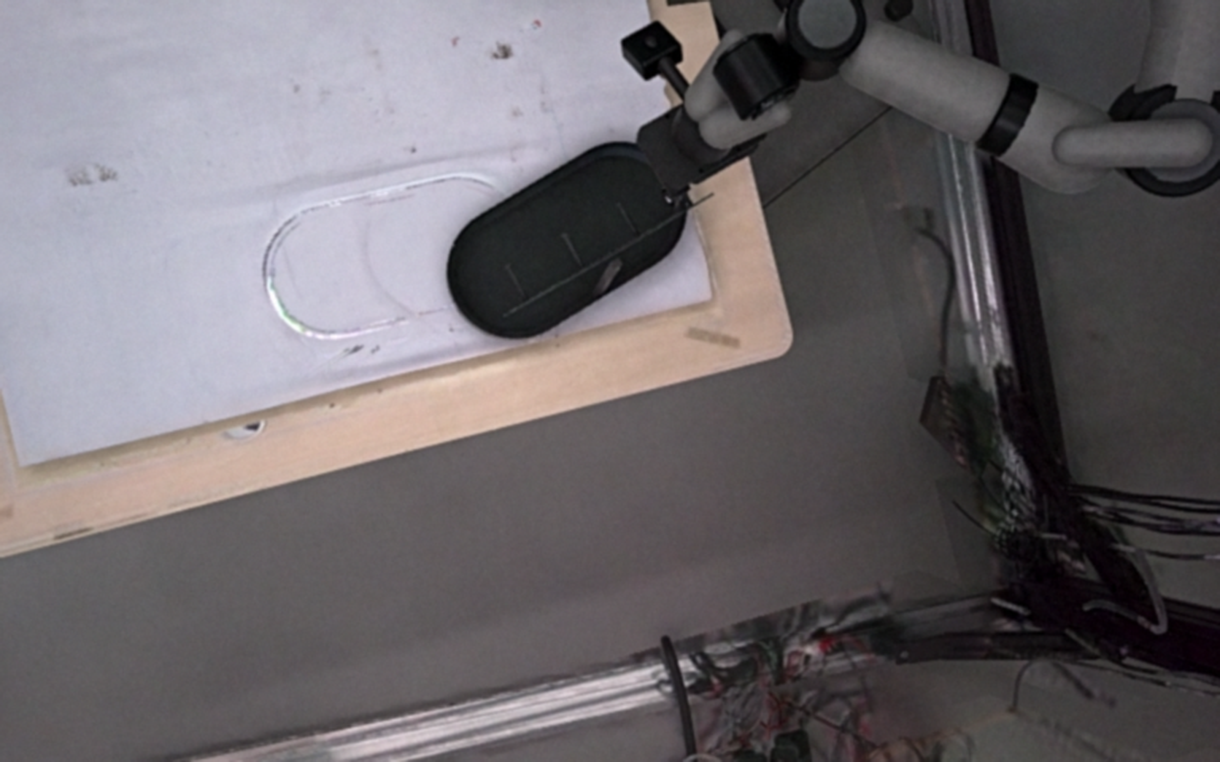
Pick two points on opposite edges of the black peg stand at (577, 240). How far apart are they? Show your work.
True span ~ 15.6 cm
Edge pixels: (538, 177), (610, 293)
Apparent span = sqrt((610 - 538)**2 + (293 - 177)**2) = 137 px
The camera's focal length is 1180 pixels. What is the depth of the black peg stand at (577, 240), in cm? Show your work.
Depth = focal length * true span / apparent span = 1180 * 15.6 / 137 = 134.4 cm
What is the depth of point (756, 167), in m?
1.86
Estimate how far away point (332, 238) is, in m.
1.33
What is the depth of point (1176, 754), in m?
2.16
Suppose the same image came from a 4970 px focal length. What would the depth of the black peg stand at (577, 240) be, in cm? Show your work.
Depth = focal length * true span / apparent span = 4970 * 15.6 / 137 = 565.9 cm
